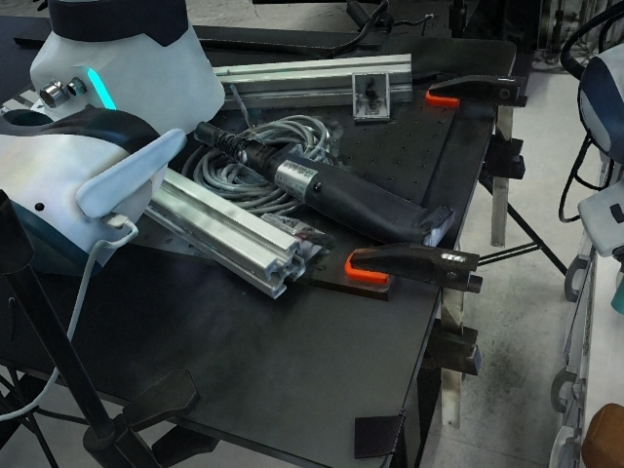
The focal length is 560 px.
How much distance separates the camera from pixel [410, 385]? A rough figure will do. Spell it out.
Forty centimetres
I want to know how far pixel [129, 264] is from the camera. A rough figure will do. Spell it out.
Fifty-three centimetres
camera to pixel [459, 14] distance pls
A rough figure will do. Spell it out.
Ninety-four centimetres
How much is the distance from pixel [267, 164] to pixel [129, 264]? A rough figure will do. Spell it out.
Sixteen centimetres
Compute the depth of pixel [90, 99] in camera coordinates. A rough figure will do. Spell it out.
Fifty-six centimetres
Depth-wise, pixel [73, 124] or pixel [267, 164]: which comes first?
Pixel [73, 124]
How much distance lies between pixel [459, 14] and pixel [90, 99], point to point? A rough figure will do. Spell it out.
Sixty-five centimetres
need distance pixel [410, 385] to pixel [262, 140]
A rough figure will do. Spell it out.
Thirty-one centimetres
